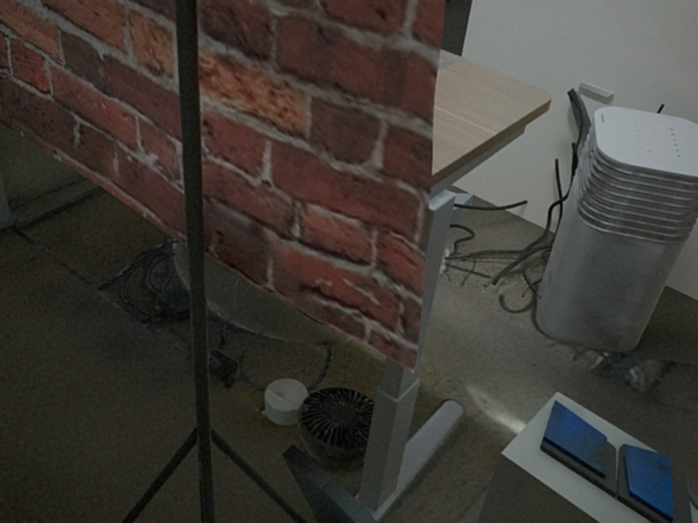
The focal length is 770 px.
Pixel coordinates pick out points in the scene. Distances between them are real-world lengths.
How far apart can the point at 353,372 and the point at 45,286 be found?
2.961 feet

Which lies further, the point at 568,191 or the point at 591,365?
the point at 568,191

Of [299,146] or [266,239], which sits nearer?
[299,146]

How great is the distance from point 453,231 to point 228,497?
1.221 metres

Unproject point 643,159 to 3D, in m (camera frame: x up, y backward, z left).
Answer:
(0.244, -1.835, -0.701)

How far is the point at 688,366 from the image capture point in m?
2.145

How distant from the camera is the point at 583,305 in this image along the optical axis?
209.0 centimetres

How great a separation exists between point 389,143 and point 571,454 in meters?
0.933

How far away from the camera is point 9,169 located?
2307 millimetres

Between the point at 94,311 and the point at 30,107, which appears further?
the point at 94,311

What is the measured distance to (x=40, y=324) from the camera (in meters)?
2.039

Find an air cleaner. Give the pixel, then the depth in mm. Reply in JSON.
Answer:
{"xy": [601, 245], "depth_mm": 1963}

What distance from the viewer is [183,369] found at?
6.439 feet

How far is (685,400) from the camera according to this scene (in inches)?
80.30

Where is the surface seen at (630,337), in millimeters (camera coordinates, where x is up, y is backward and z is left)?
(-210, -2131, -779)

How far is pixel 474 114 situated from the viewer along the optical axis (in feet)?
4.330

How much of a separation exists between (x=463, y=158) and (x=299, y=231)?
0.422 m

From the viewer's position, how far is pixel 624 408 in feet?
6.558
